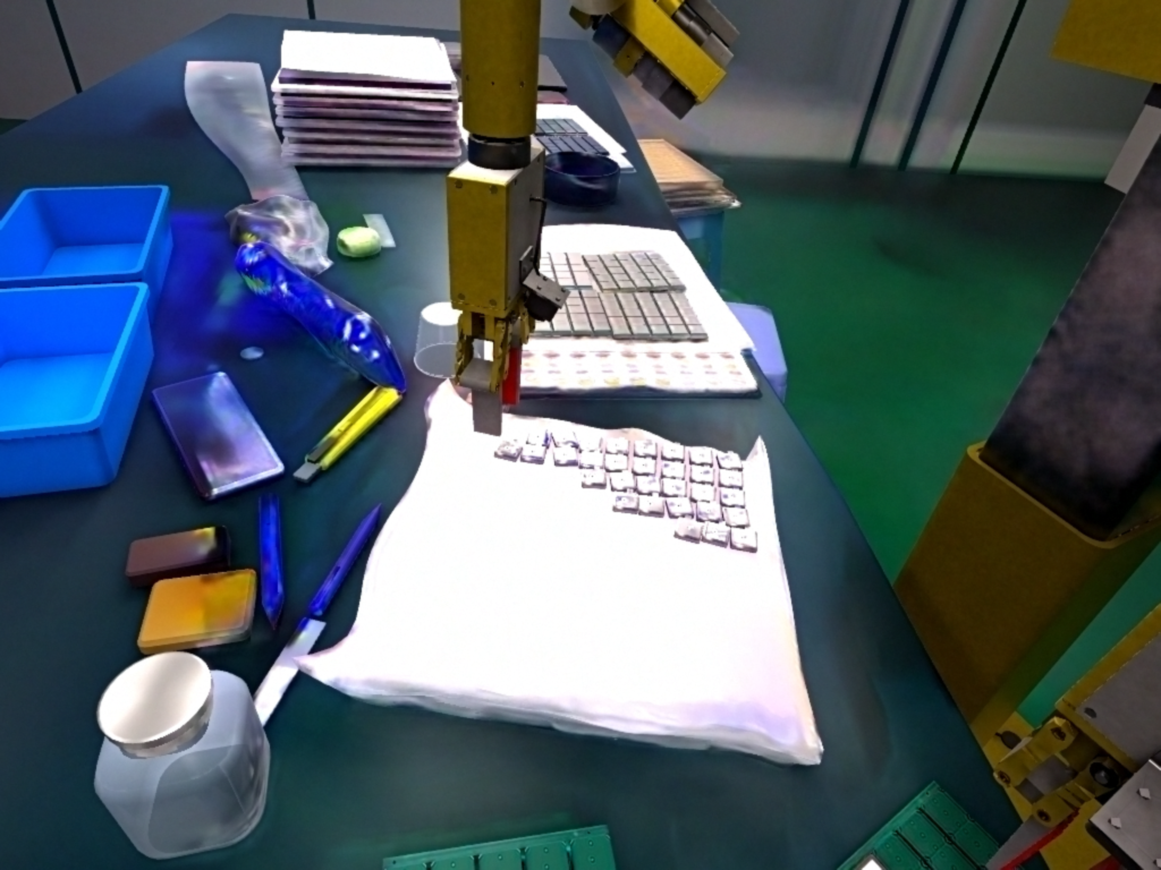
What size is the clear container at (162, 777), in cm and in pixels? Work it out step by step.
Real size ~ 9.1 cm
Opposite edges: (99, 753), (270, 758)
Size in pixels = sqrt((270 - 99)**2 + (758 - 753)**2) = 171 px
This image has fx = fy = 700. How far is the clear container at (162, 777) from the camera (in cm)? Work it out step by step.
Depth = focal length * real size / size in pixels = 700 * 9.1 / 171 = 37.3 cm
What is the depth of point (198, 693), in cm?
34.9
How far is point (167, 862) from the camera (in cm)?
38.5
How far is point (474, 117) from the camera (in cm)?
43.9
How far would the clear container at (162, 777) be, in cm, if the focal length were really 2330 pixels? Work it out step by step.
Depth = focal length * real size / size in pixels = 2330 * 9.1 / 171 = 124.0 cm
